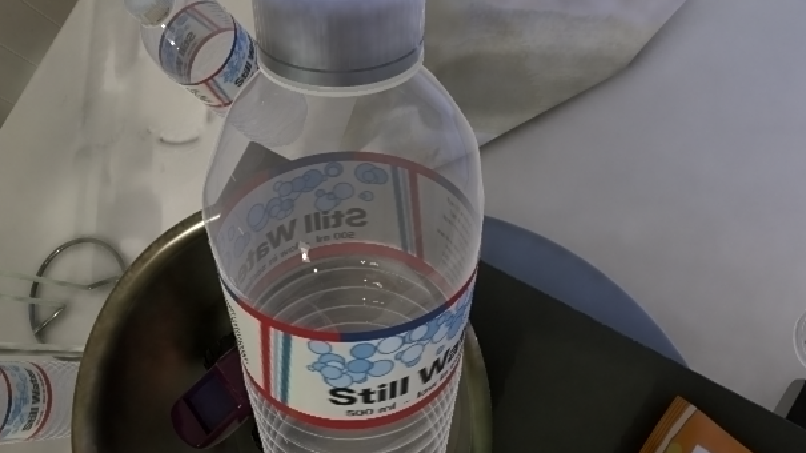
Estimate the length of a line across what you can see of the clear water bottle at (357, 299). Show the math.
True span ≈ 5.4 cm
Opposite edges: (226, 303), (471, 297)
Span in the image = √((471 - 226)² + (303 - 297)²) = 245 px
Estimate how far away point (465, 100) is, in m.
0.455
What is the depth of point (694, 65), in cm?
44.1
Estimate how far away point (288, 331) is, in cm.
12.1
